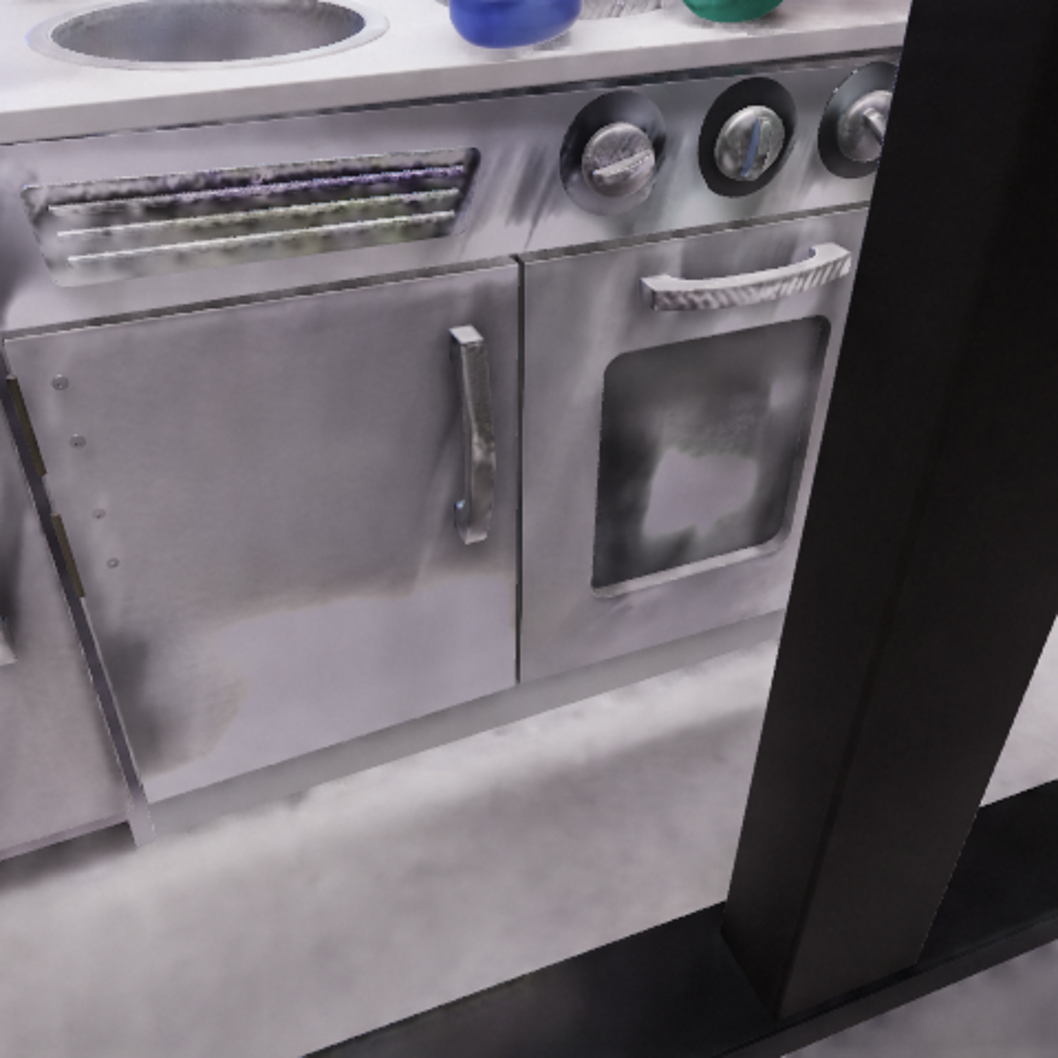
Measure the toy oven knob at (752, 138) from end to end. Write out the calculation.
Actual size ≈ 3.8 cm
Edges: (721, 171), (777, 114)
Size in pixels = √((777 − 721)² + (171 − 114)²) = 80 px
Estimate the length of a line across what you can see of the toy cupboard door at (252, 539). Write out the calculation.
Actual size ≈ 23.5 cm
Edges: (68, 568), (515, 500)
Size in pixels = √((515 − 68)² + (568 − 500)²) = 452 px
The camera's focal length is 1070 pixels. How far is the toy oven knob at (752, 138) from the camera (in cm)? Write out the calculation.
Depth = focal length × actual size ÷ size in pixels = 1070 × 3.8 ÷ 80 = 50.8 cm
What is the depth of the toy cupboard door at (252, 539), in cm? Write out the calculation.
Depth = focal length × actual size ÷ size in pixels = 1070 × 23.5 ÷ 452 = 55.6 cm
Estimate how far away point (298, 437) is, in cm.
52.5
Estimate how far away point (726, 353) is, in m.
0.62
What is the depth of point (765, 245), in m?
0.58
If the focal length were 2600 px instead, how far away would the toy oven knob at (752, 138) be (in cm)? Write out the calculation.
Depth = focal length × actual size ÷ size in pixels = 2600 × 3.8 ÷ 80 = 123.5 cm
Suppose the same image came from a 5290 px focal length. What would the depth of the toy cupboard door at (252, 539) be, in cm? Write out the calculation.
Depth = focal length × actual size ÷ size in pixels = 5290 × 23.5 ÷ 452 = 275.0 cm
